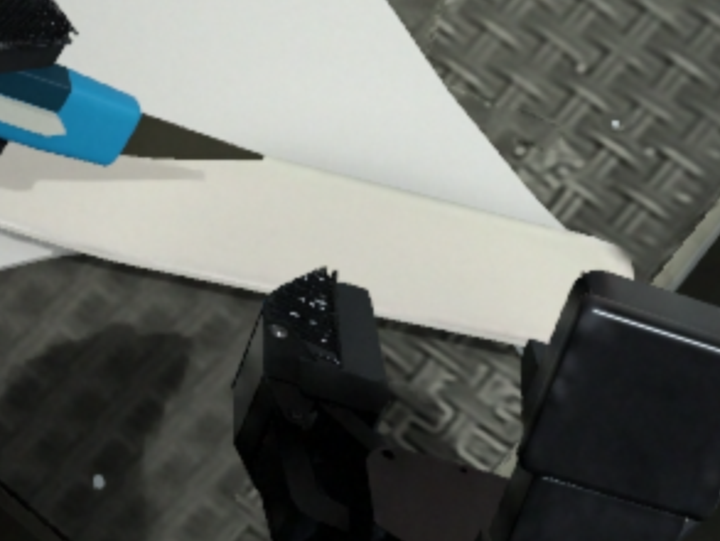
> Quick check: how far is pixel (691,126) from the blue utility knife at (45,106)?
232 millimeters.
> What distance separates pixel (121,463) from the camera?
1058 millimeters.
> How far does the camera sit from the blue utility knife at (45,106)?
977 millimeters.
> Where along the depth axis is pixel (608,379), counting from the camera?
737 millimeters.
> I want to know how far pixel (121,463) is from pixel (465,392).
118 millimeters.
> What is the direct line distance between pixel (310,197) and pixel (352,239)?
20 millimeters.
